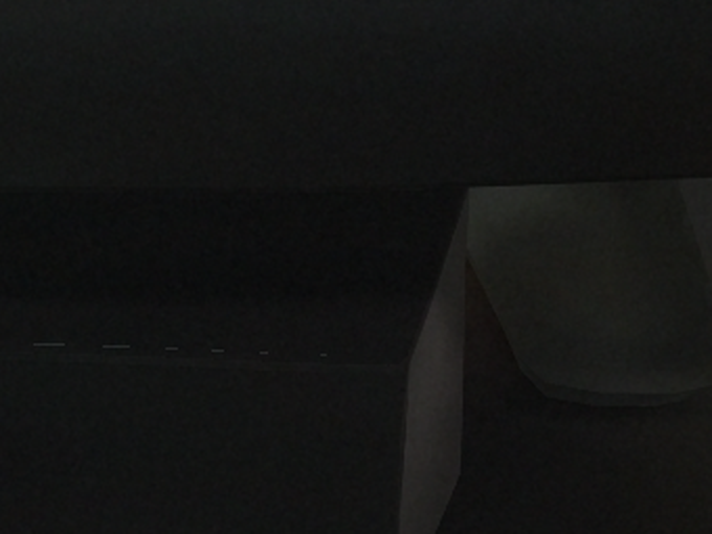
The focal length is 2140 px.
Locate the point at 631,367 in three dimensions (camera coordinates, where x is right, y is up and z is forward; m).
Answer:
(0.078, -0.028, 0.610)

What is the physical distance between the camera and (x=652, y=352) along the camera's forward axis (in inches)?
24.04

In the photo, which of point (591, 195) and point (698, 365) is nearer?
point (698, 365)

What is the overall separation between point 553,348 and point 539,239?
4.2 cm

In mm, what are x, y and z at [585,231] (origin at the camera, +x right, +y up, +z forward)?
(68, 11, 641)

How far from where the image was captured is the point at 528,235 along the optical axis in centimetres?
64.4

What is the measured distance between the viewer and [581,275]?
0.625 meters

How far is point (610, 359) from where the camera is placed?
0.610 m

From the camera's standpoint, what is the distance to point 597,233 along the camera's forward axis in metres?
0.640

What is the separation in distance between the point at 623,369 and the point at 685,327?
0.022 meters

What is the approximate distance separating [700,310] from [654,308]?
0.045ft

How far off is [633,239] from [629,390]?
5.2 cm

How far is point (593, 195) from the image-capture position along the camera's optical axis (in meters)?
0.655

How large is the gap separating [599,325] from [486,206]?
0.220ft

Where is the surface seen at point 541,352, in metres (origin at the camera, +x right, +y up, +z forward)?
(0.053, -0.024, 0.615)

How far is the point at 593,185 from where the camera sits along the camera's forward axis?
2.168 ft

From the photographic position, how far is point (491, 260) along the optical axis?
65.1cm

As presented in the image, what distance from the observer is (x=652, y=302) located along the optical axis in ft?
2.031
